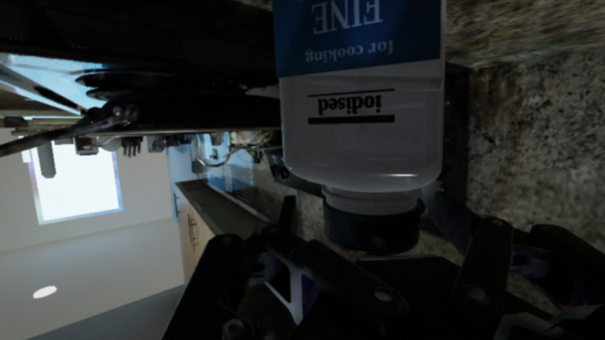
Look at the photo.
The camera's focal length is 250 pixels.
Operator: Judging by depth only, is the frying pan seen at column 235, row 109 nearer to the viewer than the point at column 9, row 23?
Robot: no
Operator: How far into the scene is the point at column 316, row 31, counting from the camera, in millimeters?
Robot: 103
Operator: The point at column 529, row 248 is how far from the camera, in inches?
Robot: 3.9
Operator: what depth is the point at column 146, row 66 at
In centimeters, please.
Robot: 18.8
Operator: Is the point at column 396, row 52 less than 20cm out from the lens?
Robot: yes
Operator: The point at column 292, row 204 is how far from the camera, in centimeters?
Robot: 13.9
